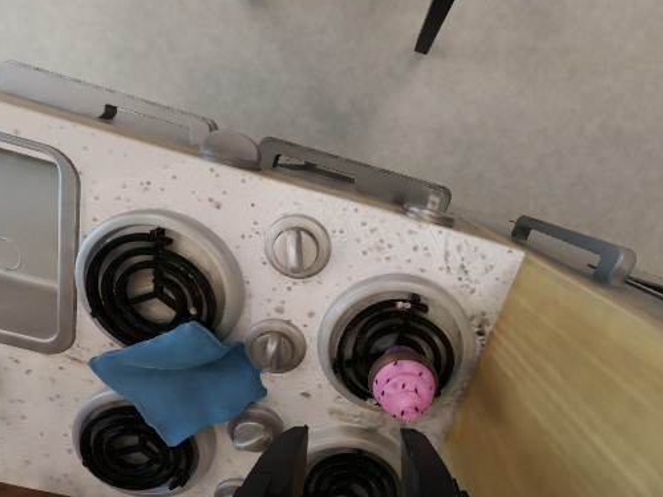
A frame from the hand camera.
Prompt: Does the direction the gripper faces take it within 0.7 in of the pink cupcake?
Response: No

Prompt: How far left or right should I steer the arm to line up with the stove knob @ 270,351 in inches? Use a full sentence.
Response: Laterally, the stove knob @ 270,351 lies away from the gripper tips by 2.9 in to the left.

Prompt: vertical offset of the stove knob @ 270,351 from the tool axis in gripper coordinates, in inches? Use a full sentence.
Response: The TCP, moving up or down in the gripper's own frame to center on the stove knob @ 270,351, needs to go 0.9 in up.

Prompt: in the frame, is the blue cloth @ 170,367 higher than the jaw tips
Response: Yes.

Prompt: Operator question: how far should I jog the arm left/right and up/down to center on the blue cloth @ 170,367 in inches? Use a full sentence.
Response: Centering the claw on the blue cloth means moving it 5.9 in to the left and 0.5 in up.

